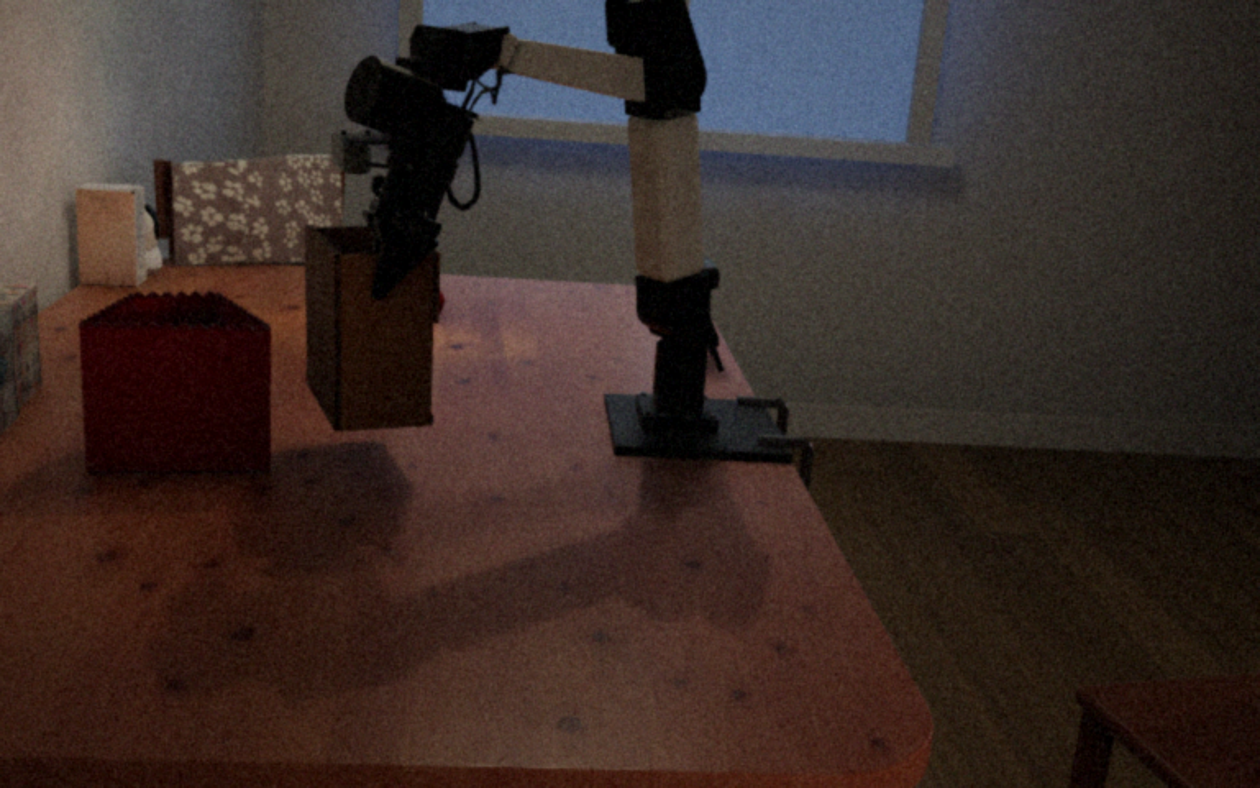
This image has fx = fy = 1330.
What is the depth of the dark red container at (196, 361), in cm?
124.5
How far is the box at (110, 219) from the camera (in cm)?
202.8
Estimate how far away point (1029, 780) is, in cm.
225.5
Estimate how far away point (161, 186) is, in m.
2.21
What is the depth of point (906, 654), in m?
2.66
